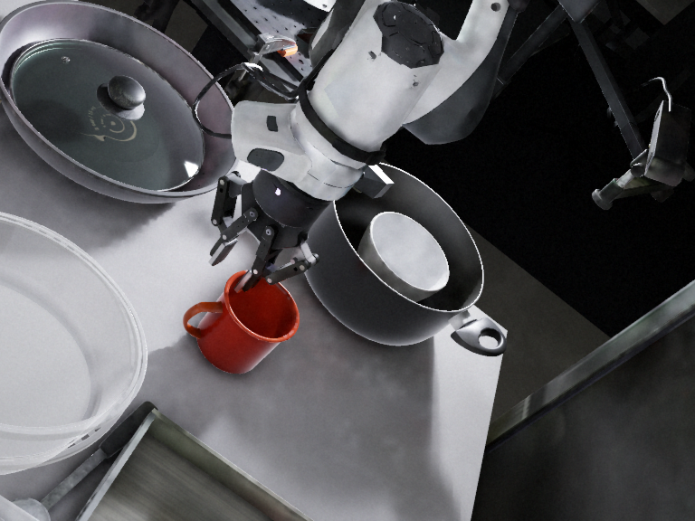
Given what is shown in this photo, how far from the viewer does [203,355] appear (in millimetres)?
947

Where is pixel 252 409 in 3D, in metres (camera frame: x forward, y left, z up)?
(0.941, 0.103, -0.162)

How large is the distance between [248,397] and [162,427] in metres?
0.13

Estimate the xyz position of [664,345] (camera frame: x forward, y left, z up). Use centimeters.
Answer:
(105.5, -39.0, -10.5)

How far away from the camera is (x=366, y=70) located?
0.72m

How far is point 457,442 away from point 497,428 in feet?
0.73

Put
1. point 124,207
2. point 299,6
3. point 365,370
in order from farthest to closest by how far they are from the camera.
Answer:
point 299,6 → point 365,370 → point 124,207

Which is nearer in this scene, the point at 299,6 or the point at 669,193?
the point at 669,193

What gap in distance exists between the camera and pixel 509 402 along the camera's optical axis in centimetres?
275.8

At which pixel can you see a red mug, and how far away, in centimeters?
(221, 339), 91.9 centimeters

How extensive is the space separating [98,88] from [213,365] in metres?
0.37

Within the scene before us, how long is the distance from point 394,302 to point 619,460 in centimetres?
31.6

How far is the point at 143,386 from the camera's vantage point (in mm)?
878

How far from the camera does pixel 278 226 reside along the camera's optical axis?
873 millimetres

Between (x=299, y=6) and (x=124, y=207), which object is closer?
(x=124, y=207)

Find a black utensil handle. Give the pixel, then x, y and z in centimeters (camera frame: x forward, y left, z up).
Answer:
[139,413], at (83.8, 20.0, -14.8)

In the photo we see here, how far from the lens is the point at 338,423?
3.282 ft

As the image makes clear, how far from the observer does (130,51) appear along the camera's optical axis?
45.58 inches

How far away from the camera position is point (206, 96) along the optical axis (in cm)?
116.7
